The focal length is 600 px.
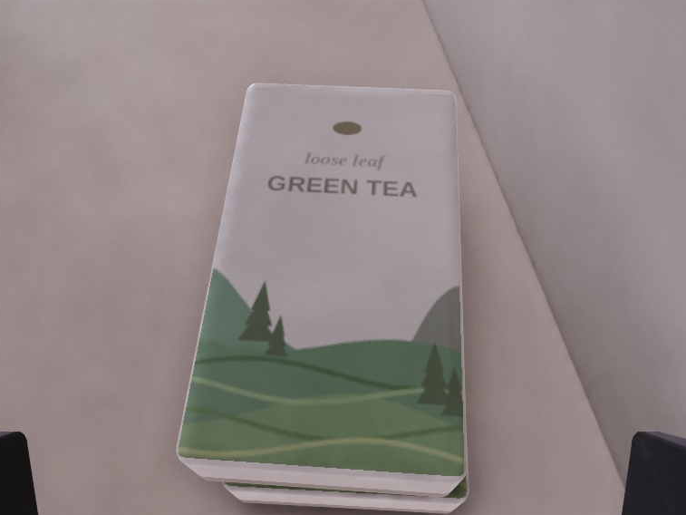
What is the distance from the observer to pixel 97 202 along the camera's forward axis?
0.672ft

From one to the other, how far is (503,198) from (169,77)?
134mm

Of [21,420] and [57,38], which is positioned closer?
[21,420]

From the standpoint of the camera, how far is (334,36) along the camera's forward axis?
0.242 meters

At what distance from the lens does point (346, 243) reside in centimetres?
13.7

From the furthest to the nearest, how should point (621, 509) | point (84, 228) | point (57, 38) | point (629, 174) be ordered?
point (57, 38)
point (84, 228)
point (621, 509)
point (629, 174)

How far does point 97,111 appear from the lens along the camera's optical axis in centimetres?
22.5

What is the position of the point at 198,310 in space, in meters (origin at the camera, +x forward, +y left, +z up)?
(0.185, 0.044, -0.016)

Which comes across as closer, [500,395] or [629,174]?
[629,174]

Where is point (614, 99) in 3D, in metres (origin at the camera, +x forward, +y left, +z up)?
(0.131, -0.059, 0.034)

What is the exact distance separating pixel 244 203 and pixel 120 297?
69mm

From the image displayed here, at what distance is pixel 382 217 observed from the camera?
14.0 cm

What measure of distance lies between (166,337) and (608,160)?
5.10 inches

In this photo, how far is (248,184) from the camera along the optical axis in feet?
0.477

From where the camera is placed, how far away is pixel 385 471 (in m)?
0.114

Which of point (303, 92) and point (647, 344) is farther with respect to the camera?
point (303, 92)

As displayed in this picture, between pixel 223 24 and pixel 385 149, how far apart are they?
13.2 centimetres

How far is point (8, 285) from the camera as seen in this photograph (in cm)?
19.0

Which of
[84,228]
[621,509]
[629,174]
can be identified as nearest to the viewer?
[629,174]

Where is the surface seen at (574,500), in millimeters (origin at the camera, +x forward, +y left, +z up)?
(157, -60, -63)

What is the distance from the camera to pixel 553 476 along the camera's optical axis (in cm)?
16.0

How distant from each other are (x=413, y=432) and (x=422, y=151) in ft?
0.225

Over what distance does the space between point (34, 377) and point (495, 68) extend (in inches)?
6.63
